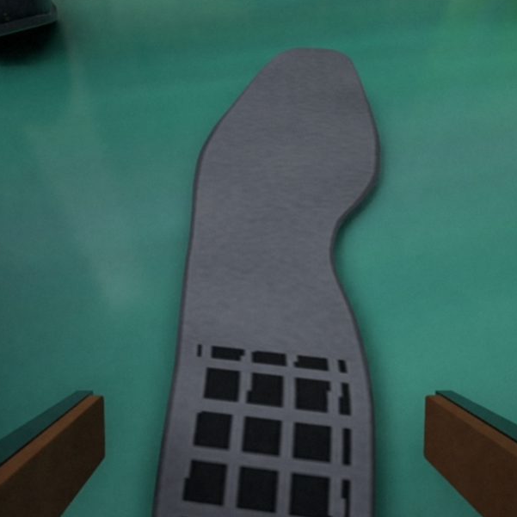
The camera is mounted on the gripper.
**Question:** Distance, please: fingertips to the grey outsole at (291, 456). Use a full sentence.
**Answer:** The separation between the fingertips and the grey outsole measures 0.020 m.

**Question:** Distance, please: fingertips to the surface at (165, 117). Use a full sentence.
**Answer:** The separation between the fingertips and the surface at (165, 117) measures 0.196 m.

**Question:** Distance, please: fingertips to the surface at (15, 297). Use a full sentence.
**Answer:** The separation between the fingertips and the surface at (15, 297) measures 0.114 m.

